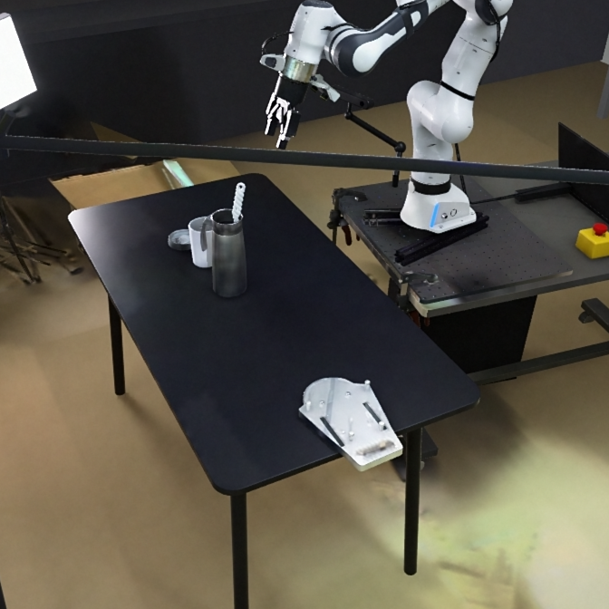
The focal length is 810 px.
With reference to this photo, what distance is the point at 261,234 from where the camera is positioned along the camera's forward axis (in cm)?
250.6

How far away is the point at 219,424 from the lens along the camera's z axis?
1.84m

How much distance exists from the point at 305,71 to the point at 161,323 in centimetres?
74.3

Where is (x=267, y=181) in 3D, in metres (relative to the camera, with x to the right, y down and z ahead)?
(-0.126, -0.421, 2.784)

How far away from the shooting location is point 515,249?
7.871 feet

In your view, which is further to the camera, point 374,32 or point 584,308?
point 584,308

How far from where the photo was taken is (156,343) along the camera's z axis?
2.07m

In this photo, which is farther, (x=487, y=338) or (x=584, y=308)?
(x=584, y=308)

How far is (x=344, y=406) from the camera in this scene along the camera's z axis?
186.8cm

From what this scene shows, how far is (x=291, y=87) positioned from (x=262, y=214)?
0.72 metres

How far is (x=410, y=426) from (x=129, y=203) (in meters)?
1.29

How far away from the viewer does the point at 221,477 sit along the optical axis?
67.42 inches

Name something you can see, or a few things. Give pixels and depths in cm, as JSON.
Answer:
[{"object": "silver metal plate", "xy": [354, 407], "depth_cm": 186.6}, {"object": "silver flask", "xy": [230, 240], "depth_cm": 213.1}, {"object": "emergency stop box", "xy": [599, 239], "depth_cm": 237.3}]

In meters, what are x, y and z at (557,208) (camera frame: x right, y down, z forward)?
(0.819, -0.309, 2.633)

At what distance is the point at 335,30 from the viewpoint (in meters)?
1.90

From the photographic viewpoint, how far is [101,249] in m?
2.42

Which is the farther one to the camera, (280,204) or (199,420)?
(280,204)

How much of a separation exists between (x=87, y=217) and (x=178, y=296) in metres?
0.54
